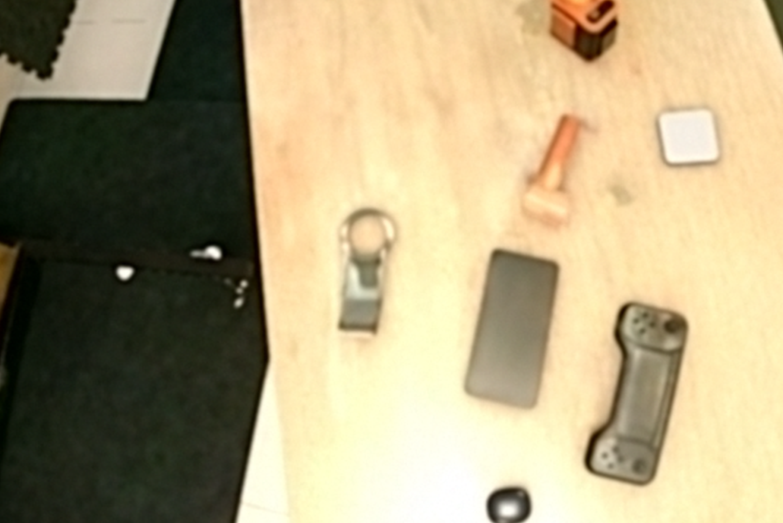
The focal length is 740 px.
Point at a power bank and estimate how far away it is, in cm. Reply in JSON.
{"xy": [520, 371], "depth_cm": 80.5}
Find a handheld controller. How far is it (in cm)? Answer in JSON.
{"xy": [624, 438], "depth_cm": 74.2}
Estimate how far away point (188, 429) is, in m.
1.729
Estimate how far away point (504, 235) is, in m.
0.842
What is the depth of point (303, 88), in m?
0.933
